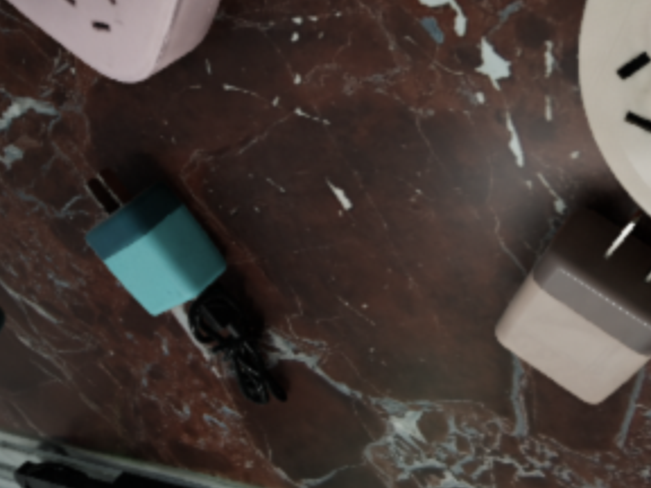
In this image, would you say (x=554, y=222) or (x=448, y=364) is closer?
(x=554, y=222)

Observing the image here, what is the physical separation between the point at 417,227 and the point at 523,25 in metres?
0.085

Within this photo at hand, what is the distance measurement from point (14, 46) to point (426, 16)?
0.193 m

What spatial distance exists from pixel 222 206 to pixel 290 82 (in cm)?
7.6

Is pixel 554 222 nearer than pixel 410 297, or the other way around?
pixel 554 222

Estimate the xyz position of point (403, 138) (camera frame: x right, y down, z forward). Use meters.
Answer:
(0.025, -0.033, 0.271)

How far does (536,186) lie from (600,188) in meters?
0.019

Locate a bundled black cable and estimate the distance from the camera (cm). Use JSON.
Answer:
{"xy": [206, 301], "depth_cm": 35.5}

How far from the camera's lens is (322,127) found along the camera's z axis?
0.946 feet

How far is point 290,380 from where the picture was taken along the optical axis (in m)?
0.389

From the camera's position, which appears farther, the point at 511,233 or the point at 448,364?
the point at 448,364

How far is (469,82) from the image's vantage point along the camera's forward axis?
24.6 centimetres

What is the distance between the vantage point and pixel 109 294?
0.436 m

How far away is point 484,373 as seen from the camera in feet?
1.026

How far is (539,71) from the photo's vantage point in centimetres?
23.1

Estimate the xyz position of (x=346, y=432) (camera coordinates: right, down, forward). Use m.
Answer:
(0.010, 0.086, 0.388)

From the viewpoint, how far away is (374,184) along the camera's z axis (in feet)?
0.950

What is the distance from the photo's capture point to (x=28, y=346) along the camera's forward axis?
53.0 cm
